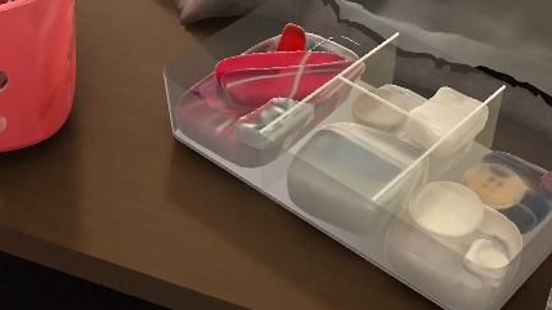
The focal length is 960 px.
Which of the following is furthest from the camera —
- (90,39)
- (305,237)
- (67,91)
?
(90,39)

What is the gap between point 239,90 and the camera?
397 millimetres

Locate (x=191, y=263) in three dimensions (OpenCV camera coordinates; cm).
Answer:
(-3.2, 4.1, 36.4)

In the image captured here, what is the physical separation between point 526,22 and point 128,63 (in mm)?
192

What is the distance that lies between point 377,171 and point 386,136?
0.02 meters

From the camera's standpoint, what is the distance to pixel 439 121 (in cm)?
38.3

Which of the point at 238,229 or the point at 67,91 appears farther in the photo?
the point at 67,91

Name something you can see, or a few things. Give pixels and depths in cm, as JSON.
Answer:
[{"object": "off-white disc", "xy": [444, 201], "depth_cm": 35.9}]

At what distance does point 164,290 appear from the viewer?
36.1cm

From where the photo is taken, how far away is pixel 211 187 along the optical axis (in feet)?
1.29

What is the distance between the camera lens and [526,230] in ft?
1.21

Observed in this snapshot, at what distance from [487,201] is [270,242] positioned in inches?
3.40

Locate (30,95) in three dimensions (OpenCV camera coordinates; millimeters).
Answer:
(-95, -23, 382)

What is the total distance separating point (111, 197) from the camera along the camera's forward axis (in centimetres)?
38.9

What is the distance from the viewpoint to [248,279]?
35.8 cm

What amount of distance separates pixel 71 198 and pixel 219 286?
7.6cm

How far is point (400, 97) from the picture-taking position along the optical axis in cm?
40.9
